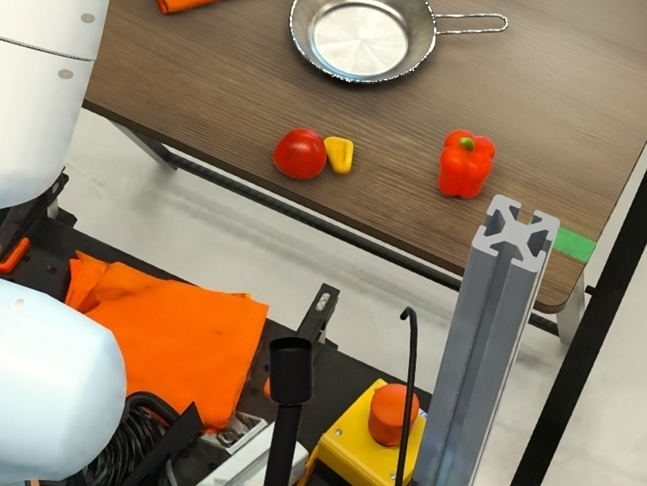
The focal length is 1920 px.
From the viewpoint of this photo, the clamp at [328, 295] is 5.2 ft away.
The Euclidean distance from the silver pan at [355, 15] to the red bell pepper at [460, 176] measures 0.8 ft.
The range from the camera to the red bell pepper at [460, 176] is 5.5 ft.
Seen from the camera, the silver pan at [355, 15] lies further off than the surface at [45, 181] by about 2.3 ft.
In this image, the depth of the yellow toy at [341, 149] is roughly 5.6 ft.
The red tomato at [298, 153] lies at roughly 5.5 ft from the camera.
The scene depth at the surface at [121, 7] is 5.9 ft.
